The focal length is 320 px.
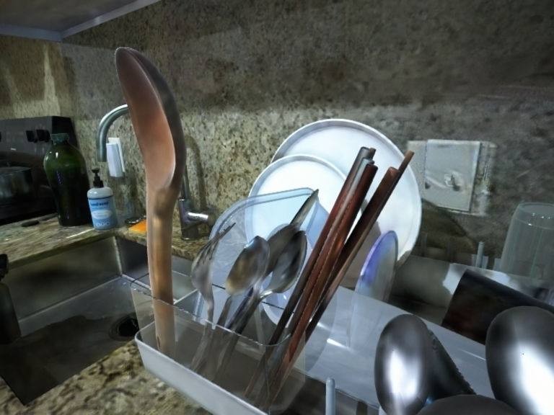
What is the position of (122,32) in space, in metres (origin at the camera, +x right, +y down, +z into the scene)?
(-0.437, -0.498, 0.917)

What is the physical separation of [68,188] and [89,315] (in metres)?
0.398

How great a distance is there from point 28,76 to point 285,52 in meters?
1.302

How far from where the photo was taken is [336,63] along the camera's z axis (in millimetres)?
585

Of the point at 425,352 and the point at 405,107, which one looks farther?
the point at 405,107

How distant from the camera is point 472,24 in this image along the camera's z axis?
45.8cm

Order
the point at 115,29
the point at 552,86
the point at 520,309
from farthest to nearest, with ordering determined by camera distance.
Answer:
the point at 115,29
the point at 552,86
the point at 520,309

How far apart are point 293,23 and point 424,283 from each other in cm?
52.0

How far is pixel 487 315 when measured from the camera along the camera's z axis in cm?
28.7

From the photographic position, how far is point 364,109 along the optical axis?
576 millimetres

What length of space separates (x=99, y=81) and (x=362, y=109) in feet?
2.959

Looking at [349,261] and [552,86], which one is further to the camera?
[552,86]

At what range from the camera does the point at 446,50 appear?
0.483 meters

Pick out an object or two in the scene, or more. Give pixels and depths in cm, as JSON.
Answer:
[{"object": "green bottle", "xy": [72, 201], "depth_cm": 99.3}, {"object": "chopstick", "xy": [292, 328], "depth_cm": 24.1}, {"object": "wooden spoon", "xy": [166, 166], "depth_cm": 24.0}]

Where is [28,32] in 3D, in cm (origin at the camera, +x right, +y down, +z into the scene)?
(-80.5, -56.9, 104.7)

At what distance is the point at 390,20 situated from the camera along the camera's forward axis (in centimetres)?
51.7

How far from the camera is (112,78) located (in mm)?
1004

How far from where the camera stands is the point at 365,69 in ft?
1.831
